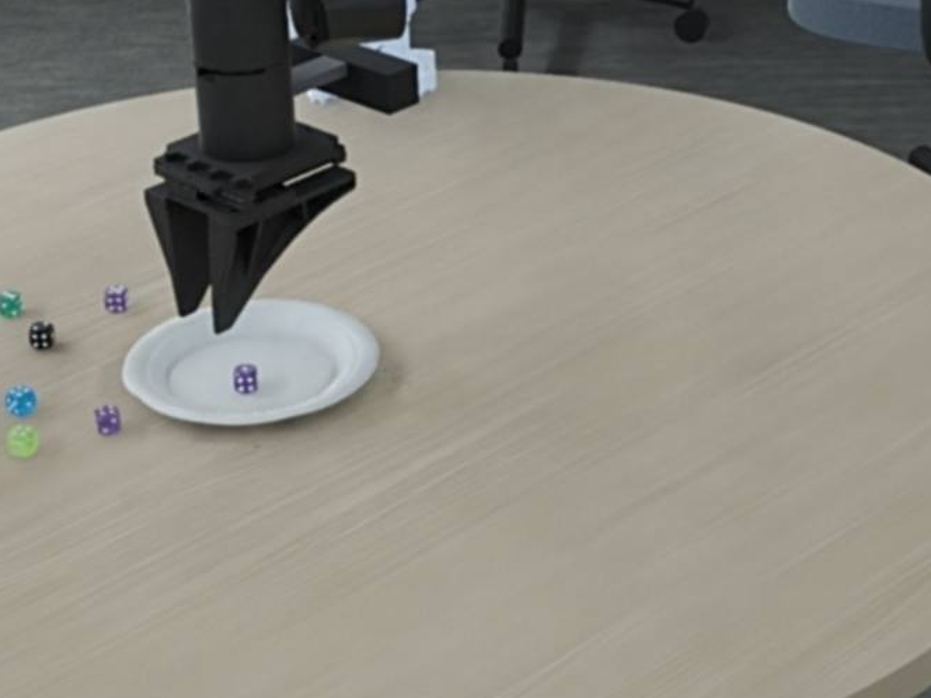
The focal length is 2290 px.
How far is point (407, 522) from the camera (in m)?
1.258
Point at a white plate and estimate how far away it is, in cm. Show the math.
Position in the image: (338, 353)
Opposite edges: (124, 362), (376, 362)
Apparent size = 376 - 124 = 252 px
True size ~ 15.7 cm
Depth = focal length * true size / apparent size = 2290 * 15.7 / 252 = 142.7 cm
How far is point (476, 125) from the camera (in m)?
1.740
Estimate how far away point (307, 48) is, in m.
1.392
